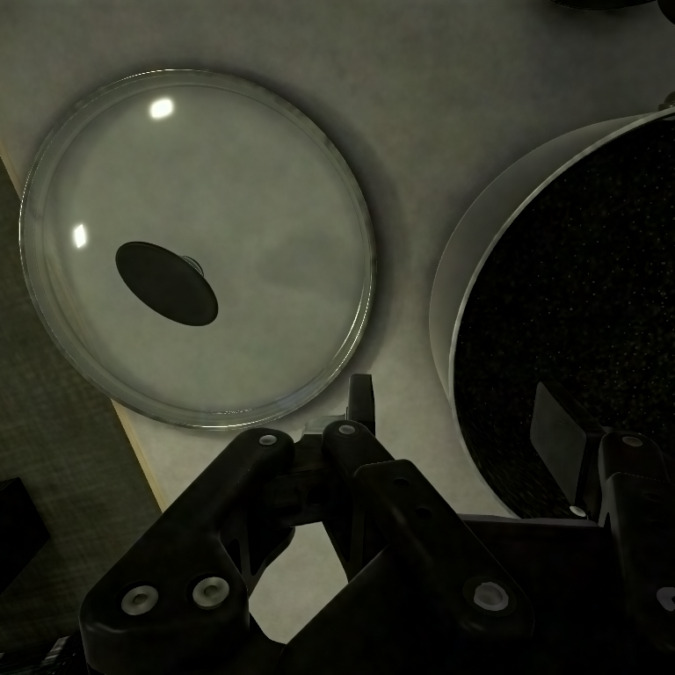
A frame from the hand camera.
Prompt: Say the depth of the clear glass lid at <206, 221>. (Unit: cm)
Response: 29.7 cm

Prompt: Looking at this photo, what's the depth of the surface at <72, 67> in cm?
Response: 30.8 cm

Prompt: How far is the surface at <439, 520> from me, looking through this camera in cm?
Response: 8.4 cm

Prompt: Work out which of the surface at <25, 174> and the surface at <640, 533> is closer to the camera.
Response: the surface at <640, 533>

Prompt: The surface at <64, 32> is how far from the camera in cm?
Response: 30.2 cm

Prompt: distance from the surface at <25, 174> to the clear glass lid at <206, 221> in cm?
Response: 13.7 cm

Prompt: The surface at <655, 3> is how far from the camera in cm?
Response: 27.8 cm

